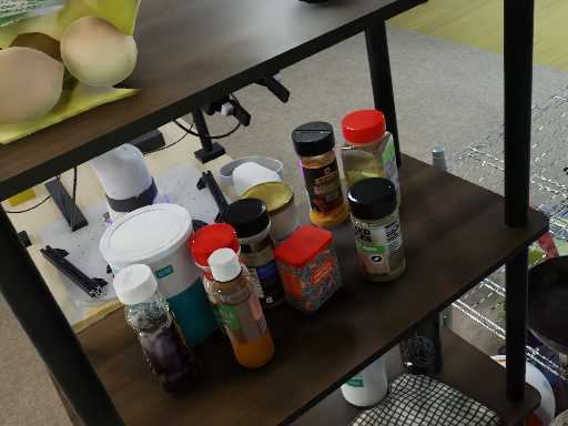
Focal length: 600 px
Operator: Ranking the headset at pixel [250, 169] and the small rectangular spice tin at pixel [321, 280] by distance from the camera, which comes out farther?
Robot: The headset.
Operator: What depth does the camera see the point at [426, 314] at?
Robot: ~0.674 m.
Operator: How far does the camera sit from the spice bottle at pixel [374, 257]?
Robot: ~0.710 m.
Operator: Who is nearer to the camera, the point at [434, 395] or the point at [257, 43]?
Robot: The point at [257, 43].
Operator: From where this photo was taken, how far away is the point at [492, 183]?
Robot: ~2.604 m.
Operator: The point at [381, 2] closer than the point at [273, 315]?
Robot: Yep.
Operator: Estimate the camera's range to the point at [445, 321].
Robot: ~1.312 m.
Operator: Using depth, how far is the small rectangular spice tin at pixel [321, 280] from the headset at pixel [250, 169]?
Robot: ~0.919 m.
